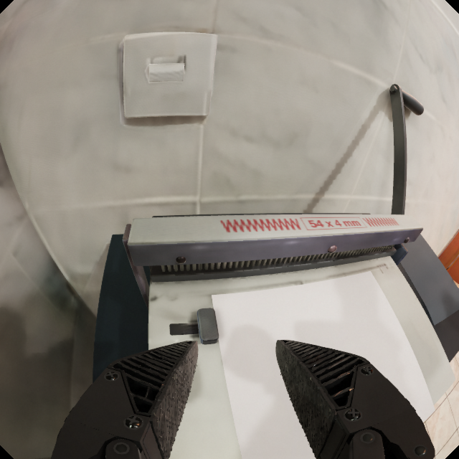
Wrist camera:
### how much do we translate the arm in the plane perpendicular to the gripper's axis to target the white wall switch at (182, 104)
(Unit: mm) Leave out the unit. Use signs: + is right and up.
-66, 234

### how much to move the arm left or right and up or down so it lines up with the white wall switch rocker
(Unit: mm) Leave out the unit. Positive means right and up.
-94, 264

### which way to nudge the arm for pixel (45, 162), left or right
left

